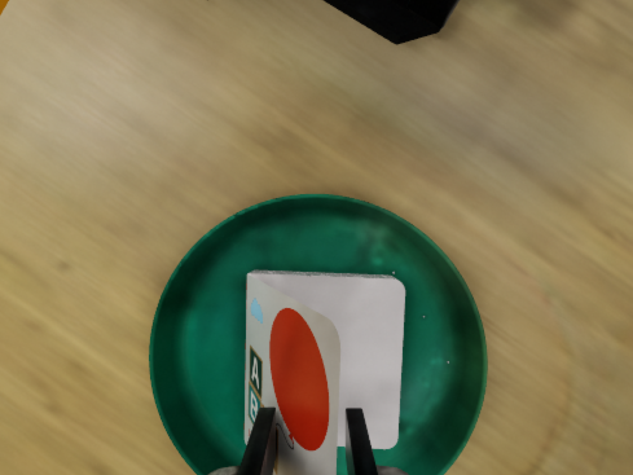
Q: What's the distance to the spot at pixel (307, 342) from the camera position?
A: Approximately 3.4 inches.
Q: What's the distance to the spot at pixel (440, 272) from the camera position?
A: Approximately 5.7 inches.
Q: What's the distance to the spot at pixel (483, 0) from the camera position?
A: Approximately 6.0 inches.
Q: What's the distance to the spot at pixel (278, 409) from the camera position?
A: Approximately 4.1 inches.
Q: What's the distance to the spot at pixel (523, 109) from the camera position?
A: Approximately 5.9 inches.
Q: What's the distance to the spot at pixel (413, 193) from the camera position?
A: Approximately 6.1 inches.
